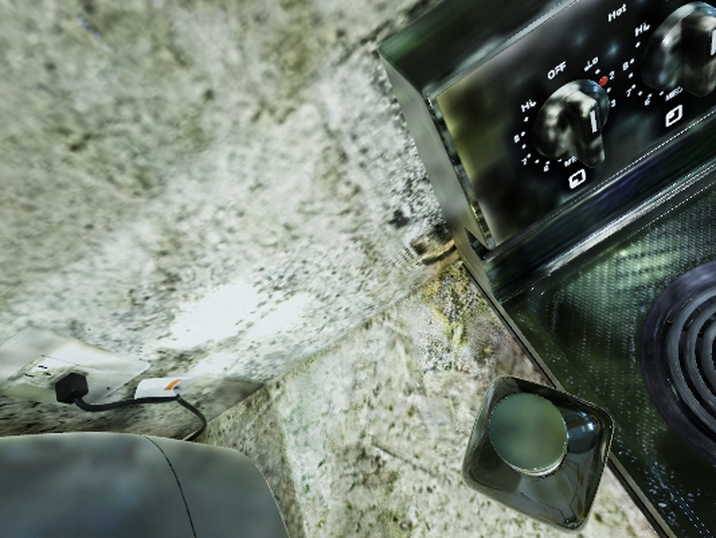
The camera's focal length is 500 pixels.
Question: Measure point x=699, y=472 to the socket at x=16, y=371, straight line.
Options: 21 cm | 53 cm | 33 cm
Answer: 53 cm

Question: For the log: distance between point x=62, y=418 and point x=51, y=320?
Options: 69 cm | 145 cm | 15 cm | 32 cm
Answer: 15 cm

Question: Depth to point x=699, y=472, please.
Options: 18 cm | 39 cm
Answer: 39 cm

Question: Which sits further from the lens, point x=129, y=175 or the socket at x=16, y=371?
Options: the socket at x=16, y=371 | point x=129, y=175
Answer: the socket at x=16, y=371

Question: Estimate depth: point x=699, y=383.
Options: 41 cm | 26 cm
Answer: 41 cm

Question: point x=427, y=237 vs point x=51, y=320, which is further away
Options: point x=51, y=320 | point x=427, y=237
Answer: point x=427, y=237

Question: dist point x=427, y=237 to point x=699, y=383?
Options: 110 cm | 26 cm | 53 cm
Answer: 26 cm

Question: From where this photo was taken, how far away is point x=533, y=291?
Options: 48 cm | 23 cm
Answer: 48 cm

